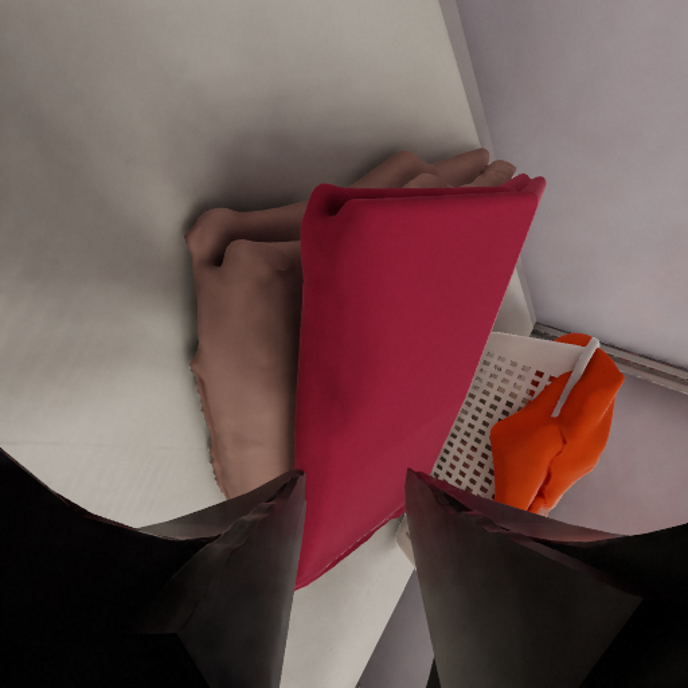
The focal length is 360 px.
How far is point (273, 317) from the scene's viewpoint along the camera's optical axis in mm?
132

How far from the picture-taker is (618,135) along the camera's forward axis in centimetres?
24.0

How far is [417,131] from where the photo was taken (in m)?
0.21

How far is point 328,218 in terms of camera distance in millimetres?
100

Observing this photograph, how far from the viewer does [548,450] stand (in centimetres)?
34.8

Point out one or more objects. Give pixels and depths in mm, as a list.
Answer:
- white plastic basket (496, 356): 416 mm

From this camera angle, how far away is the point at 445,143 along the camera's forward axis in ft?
0.77

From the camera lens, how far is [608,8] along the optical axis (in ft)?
0.58

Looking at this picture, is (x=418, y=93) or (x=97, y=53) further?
(x=418, y=93)

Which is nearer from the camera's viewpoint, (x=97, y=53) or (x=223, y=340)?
(x=97, y=53)

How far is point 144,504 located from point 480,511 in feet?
0.52

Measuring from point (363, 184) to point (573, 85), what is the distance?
159 millimetres

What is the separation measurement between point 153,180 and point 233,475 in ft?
0.42

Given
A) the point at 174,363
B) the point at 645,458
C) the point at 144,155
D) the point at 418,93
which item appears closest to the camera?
the point at 144,155

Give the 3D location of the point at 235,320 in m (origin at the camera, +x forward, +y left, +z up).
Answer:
(0.133, 0.040, 0.009)

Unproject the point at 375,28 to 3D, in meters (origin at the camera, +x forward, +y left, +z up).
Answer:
(0.163, -0.014, 0.142)

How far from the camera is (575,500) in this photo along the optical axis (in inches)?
23.20

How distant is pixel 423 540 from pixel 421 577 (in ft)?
0.03
